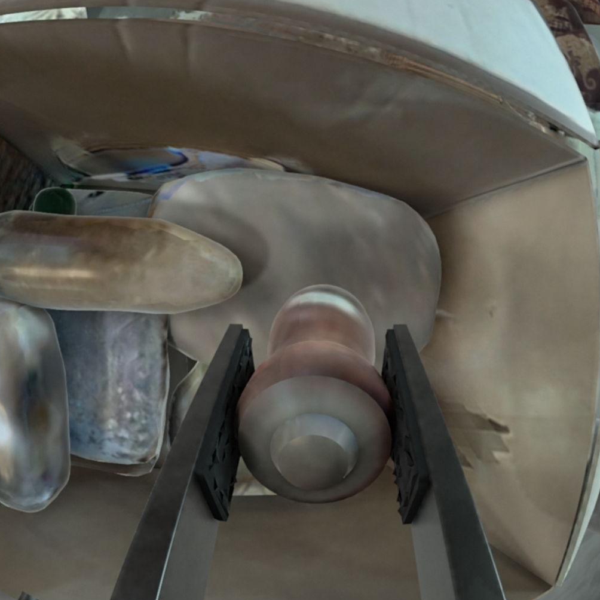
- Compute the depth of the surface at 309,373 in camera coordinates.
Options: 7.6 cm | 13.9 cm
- 7.6 cm
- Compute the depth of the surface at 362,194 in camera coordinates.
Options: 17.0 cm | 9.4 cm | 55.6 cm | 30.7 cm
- 30.7 cm
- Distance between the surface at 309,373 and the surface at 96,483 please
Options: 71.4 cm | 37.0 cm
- 37.0 cm
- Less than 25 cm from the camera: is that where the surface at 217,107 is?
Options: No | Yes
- Yes
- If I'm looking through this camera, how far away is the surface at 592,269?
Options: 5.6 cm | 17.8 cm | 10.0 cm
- 17.8 cm
